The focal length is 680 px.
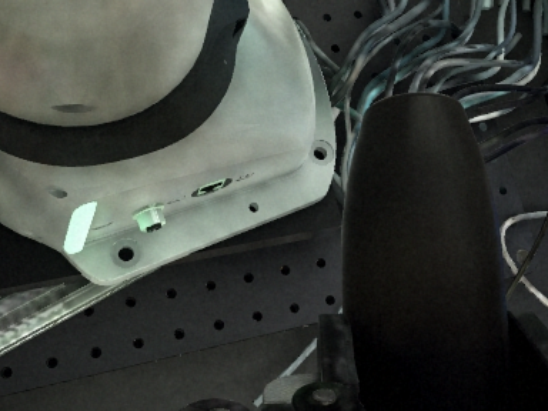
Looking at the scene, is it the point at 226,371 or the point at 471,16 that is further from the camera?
the point at 471,16

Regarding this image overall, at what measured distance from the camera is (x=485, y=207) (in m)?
0.155

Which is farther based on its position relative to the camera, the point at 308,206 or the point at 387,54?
the point at 387,54

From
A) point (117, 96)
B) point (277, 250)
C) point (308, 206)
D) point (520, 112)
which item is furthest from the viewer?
point (520, 112)

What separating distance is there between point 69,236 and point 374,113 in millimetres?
219

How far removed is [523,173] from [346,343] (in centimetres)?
42.5

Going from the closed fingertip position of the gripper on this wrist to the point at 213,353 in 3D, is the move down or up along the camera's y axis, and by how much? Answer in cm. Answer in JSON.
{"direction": "down", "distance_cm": 6.0}

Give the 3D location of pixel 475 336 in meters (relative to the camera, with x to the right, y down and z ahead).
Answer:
(0.043, 0.028, 0.146)

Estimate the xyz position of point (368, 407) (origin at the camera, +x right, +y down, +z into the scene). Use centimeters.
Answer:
(2.1, 4.4, 14.9)

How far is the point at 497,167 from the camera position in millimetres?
506

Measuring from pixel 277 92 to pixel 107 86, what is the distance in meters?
0.130

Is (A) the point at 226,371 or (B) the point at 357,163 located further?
(A) the point at 226,371

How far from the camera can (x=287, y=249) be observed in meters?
0.453

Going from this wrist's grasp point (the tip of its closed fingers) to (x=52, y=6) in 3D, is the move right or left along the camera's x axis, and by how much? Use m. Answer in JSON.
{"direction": "left", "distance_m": 0.095}

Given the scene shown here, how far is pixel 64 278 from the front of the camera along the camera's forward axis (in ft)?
1.240

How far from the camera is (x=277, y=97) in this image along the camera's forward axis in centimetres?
34.3

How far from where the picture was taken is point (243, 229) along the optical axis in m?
0.397

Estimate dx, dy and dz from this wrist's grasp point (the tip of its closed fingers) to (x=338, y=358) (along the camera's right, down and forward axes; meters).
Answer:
(-0.023, -0.004, -0.027)

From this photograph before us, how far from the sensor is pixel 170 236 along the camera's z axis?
0.385 meters

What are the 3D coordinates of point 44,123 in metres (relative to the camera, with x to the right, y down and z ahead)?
(-0.084, -0.030, 0.251)

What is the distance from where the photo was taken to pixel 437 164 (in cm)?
15.4

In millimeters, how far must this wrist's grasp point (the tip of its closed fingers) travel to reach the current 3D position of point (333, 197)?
259

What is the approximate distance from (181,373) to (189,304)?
0.146 ft

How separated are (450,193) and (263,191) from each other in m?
0.257

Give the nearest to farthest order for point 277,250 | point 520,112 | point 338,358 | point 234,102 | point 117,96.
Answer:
point 338,358
point 117,96
point 234,102
point 277,250
point 520,112

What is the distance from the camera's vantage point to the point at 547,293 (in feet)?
1.662

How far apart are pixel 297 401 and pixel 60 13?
0.407ft
